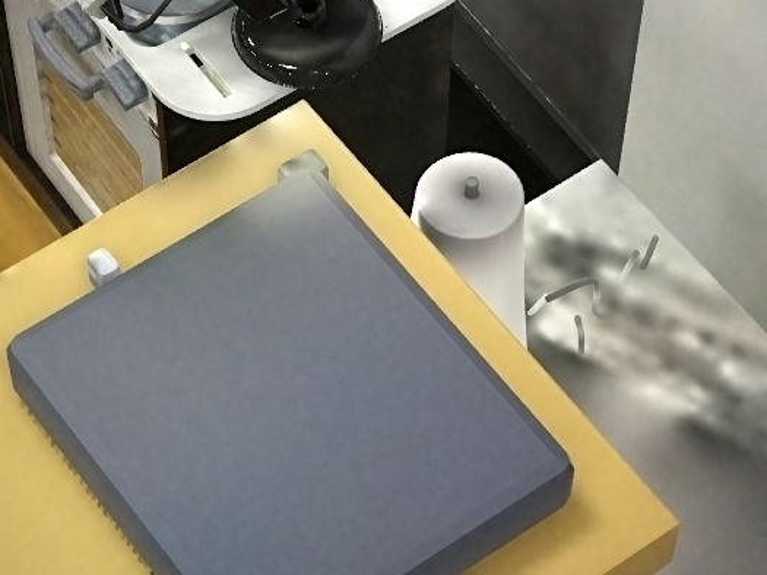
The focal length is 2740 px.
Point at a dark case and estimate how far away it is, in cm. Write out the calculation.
Location: (403, 463)
Edges: (130, 542), (439, 307)
Apparent size = sqrt((439 - 130)**2 + (542 - 307)**2) = 388 px
Physical size ~ 20.0 cm
Distance from the camera = focal length * physical size / apparent size = 2740 * 20.0 / 388 = 141.2 cm
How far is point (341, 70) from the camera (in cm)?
213.4
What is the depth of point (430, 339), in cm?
139.0
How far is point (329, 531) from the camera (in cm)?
133.0
